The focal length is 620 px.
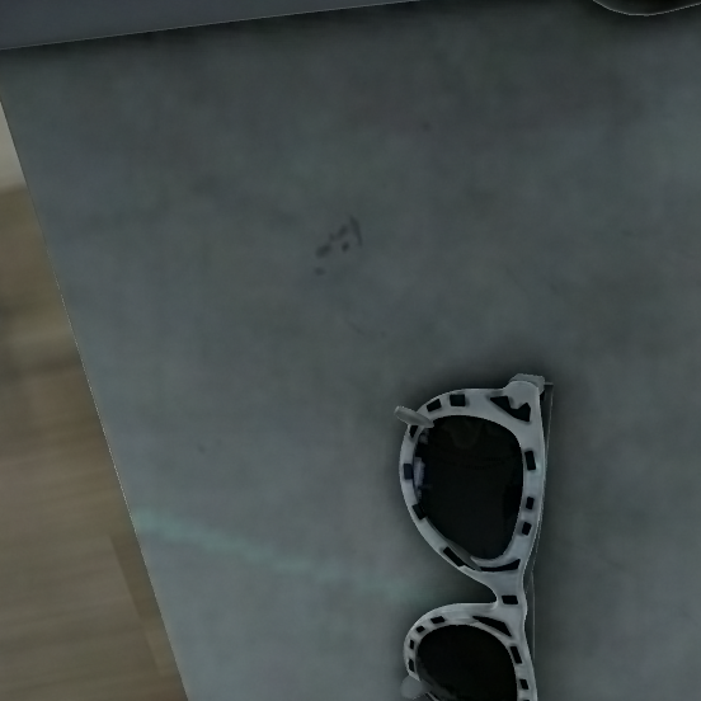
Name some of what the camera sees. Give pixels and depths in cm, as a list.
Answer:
- white sunglasses (465,459): 17.4 cm

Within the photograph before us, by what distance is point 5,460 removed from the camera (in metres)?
0.891

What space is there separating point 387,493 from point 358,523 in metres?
0.014

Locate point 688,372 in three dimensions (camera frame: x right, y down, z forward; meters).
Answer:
(0.105, 0.007, 0.176)

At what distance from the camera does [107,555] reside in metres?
0.907

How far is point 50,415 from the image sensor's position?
869mm

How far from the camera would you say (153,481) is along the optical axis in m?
0.206

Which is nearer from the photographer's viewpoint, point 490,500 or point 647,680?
point 490,500

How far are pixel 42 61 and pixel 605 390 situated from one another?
7.26 inches

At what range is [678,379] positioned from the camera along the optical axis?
6.98 inches

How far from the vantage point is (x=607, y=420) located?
0.183 meters

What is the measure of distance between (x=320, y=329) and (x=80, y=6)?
0.095 m

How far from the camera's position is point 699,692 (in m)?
0.200

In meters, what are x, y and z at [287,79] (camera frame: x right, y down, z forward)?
(-0.016, -0.074, 0.174)

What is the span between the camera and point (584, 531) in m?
0.192

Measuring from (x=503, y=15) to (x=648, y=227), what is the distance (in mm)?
71
